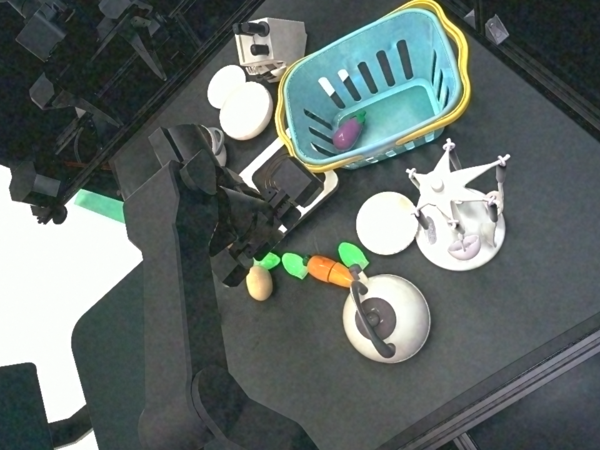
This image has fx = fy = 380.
(1) Which is at less depth: the toy eggplant near <349, 134> or point <230, 134>? Format: JSON
Solution: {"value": "toy eggplant near <349, 134>"}
(2) How far does the teal basket near <397, 117> sit from the toy plate near <375, 221> (cm)? Format: JSON
Solution: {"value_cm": 17.9}
(3) Which one is more distant from the lens: the teal basket near <397, 117> or the white bowl near <245, 99>? Format: JSON
Solution: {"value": "white bowl"}
(4) Which is nearer to us in this shot, point <51, 152> or the toy plate near <375, 221>? Format: JSON
Solution: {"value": "toy plate near <375, 221>"}
(5) Would you say point <547, 13> or point <424, 347> is farther from the camera? Format: JSON
Solution: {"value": "point <424, 347>"}
(6) Give the 3D distance separating point <230, 134> and the white bowl near <245, 99>. Give it in cm. Format: JSON
Solution: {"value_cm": 8.4}
(7) Give me the range from the camera to point <305, 350>. Give it in cm. Format: JSON
Solution: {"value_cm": 62.4}
